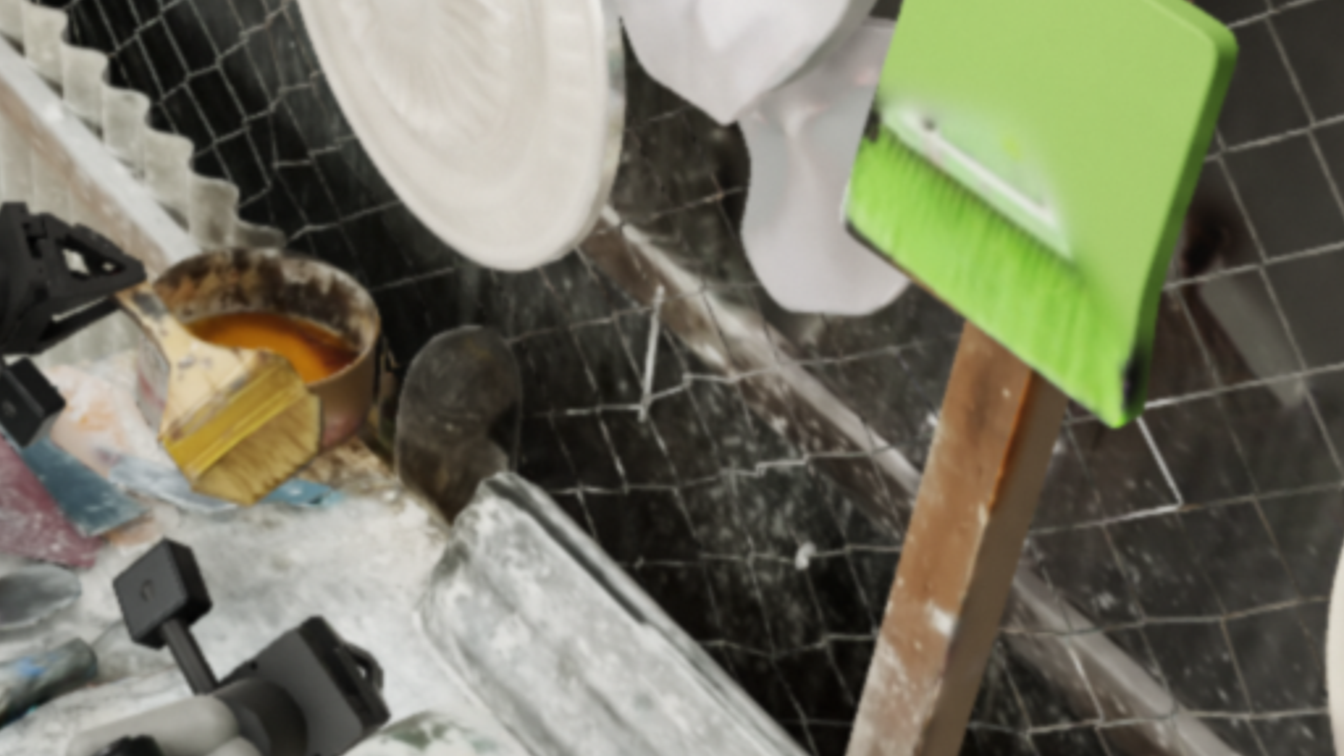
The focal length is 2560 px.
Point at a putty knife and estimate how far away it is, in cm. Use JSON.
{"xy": [69, 662], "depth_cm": 170.2}
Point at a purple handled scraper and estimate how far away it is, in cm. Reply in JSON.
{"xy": [9, 594], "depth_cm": 176.4}
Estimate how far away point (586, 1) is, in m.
1.553
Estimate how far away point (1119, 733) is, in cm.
172.6
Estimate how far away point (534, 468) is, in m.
2.341
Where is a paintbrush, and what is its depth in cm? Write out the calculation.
Position in the image: (237, 410)
Endpoints: (138, 283), (283, 482)
Size in pixels = √((283 − 138)² + (482 − 283)²) = 246 px
Real size ≈ 16.3 cm
Distance = focal length × real size ÷ size in pixels = 2560 × 16.3 ÷ 246 = 169.6 cm
